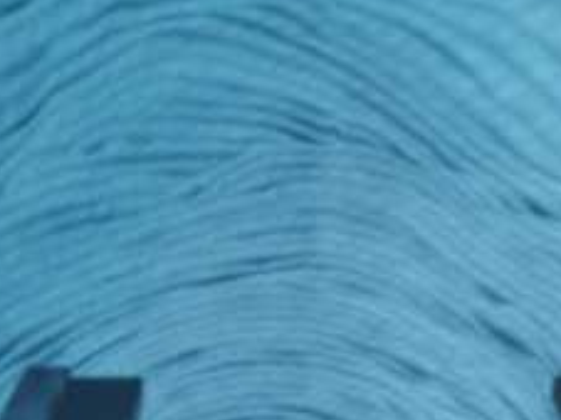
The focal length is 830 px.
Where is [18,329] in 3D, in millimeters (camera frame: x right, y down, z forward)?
(-41, 19, 130)

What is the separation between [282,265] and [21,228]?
2.61 inches

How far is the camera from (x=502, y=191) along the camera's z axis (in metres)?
0.132

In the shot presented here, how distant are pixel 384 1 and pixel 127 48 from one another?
0.038 metres

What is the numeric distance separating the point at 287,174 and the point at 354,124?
0.059 ft

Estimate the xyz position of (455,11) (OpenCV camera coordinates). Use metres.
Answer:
(0.026, -0.029, 0.119)

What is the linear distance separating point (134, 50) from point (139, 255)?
0.045m

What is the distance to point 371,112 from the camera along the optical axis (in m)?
0.135

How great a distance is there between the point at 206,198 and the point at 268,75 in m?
0.029

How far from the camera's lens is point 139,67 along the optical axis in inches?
4.55

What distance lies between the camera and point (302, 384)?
197mm

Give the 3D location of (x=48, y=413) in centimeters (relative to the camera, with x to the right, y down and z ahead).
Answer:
(-2.2, 1.9, 7.8)

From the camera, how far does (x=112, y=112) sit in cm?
11.9

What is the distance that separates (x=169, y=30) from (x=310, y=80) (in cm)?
2.7

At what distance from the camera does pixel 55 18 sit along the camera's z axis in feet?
0.330

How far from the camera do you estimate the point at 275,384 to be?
0.646 feet

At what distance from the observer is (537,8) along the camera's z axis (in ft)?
0.385

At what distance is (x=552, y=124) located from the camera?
11.9cm
